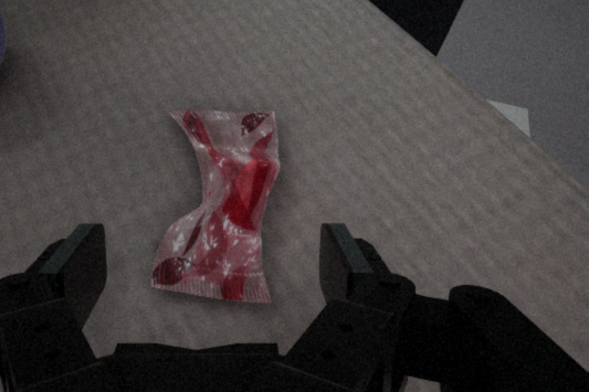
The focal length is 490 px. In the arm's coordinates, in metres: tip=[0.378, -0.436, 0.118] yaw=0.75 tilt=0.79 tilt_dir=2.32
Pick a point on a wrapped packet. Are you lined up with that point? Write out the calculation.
Wrapped packet: pixel (199, 249)
Where the gripper would land, going straight down: (217, 287)
Gap right in the picture ≈ -0.006 m
Gap up in the picture ≈ 0.014 m
Picture right, in the arm's axes = (cos(yaw), sin(yaw)) = (cos(0.75), sin(0.75)) = (0.732, 0.682)
Picture up, in the arm's axes = (-sin(yaw), cos(yaw)) = (-0.682, 0.732)
Move = gap right × picture right + gap up × picture up = -0.006 × (0.732, 0.682) + 0.014 × (-0.682, 0.732) = (-0.014, 0.006) m
Target = tip + move = (0.378, -0.436) + (-0.014, 0.006) = (0.364, -0.430) m
Length of the move = √((-0.014)² + 0.006²) = 0.015 m
Lined up (within 0.02 m)? 0.015 < 0.02, so yes
